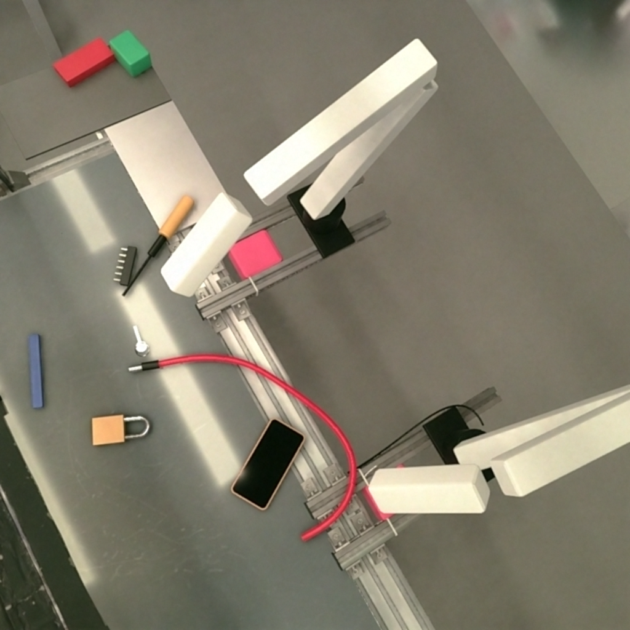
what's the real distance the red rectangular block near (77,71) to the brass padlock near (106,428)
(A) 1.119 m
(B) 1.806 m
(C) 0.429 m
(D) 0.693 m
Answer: D
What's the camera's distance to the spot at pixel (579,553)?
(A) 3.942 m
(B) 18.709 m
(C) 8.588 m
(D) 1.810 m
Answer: D
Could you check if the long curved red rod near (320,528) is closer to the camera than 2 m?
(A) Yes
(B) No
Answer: A
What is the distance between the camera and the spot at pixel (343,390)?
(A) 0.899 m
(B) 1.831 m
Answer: B
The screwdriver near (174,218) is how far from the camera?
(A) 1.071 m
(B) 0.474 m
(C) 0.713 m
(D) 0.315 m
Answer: A
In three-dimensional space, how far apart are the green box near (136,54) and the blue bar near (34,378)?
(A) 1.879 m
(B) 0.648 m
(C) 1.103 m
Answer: B
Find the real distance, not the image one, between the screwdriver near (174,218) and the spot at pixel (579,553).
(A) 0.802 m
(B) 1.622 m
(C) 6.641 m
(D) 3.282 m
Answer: B
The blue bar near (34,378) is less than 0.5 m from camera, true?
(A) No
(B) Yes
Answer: A
